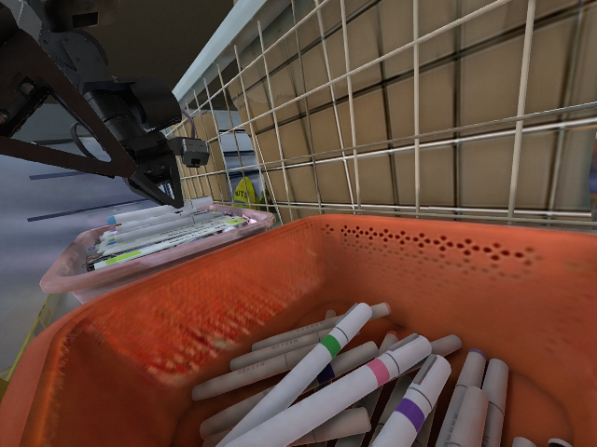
is the long flat packet seen at [109, 261] nearer to camera compared to the white marker seen at [336, 396]
A: Yes
B: No
B
Need to know the nearer one: point [271, 392] or point [377, 35].
A: point [271, 392]
B: point [377, 35]
A
Where along the depth axis is point [392, 187], counting from the camera?
A: 108.3 centimeters
B: 26.4 centimeters
C: 53.5 centimeters
D: 219.5 centimeters
B
Which one is less deep in the scene, point [336, 260] or point [430, 163]?
A: point [336, 260]
B: point [430, 163]
B
When you look at this photo, can you tell me which of the two, point [99, 402] or point [170, 124], is positioned farther away from the camera that took it?
A: point [170, 124]
B: point [99, 402]
A
